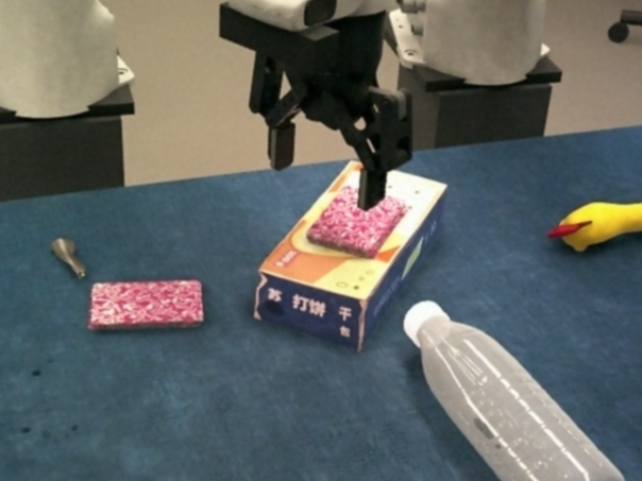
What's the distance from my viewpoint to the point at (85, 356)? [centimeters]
90.5

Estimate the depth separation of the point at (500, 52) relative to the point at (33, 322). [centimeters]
38.8

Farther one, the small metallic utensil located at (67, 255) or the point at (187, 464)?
small metallic utensil located at (67, 255)

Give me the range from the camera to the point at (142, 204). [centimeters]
109.4

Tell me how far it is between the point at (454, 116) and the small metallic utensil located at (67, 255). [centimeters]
52.9

